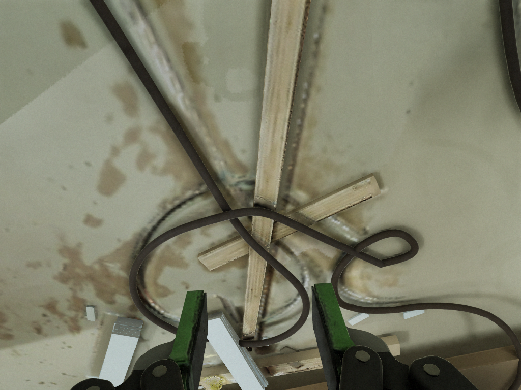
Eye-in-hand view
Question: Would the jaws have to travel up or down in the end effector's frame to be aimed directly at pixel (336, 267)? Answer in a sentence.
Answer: In gripper coordinates, the vertical direction toward pixel (336, 267) is down.

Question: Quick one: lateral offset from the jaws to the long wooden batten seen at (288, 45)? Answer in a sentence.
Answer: To line the gripper up with the long wooden batten seen at (288, 45), it needs to move 2.2 centimeters right.

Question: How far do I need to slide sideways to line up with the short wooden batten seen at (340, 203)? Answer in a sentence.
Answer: Laterally, the short wooden batten seen at (340, 203) lies away from the gripper tips by 7.5 centimeters right.

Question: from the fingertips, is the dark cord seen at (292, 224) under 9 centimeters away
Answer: No

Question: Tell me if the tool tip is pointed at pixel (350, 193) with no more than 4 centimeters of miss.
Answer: No

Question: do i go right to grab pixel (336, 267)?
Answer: Yes

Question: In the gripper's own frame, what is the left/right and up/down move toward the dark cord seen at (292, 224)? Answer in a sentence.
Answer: In the gripper's frame, pointing the fingers straight at the dark cord seen at (292, 224) calls for a shift of 3.2 centimeters right and 2.6 centimeters down.

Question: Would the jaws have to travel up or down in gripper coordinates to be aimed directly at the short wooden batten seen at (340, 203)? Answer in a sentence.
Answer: For pointing at the short wooden batten seen at (340, 203), the required vertical shift in the end effector's frame is down.

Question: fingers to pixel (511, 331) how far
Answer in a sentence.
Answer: The Euclidean distance from the gripper fingertips to pixel (511, 331) is 37.3 centimeters.

